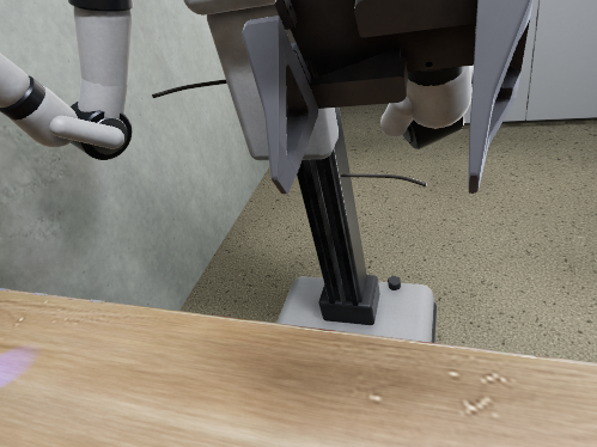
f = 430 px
Operator: Taking 69 centimetres as the threshold, is the spot at pixel column 180, row 161 beyond it from the camera?
Robot: yes
Operator: Compute the depth of the spot at pixel column 125, row 418 in camera coordinates. Round it. Spell it out.
Robot: forty-one centimetres
Operator: What's farther from the viewpoint: the spot at pixel column 279, row 220 or the spot at pixel column 341, row 0?
Robot: the spot at pixel column 279, row 220
Operator: Is the spot at pixel column 455, row 412 at a shallower depth than the spot at pixel column 366, row 213?
Robot: yes
Operator: Distance, the spot at pixel column 535, row 274 to the spot at pixel column 341, row 0? Round it. Spell it out.
Robot: one hundred fifty-six centimetres
Operator: Is the spot at pixel column 535, row 274 less than 200 centimetres away from where the picture was taken?
Robot: yes
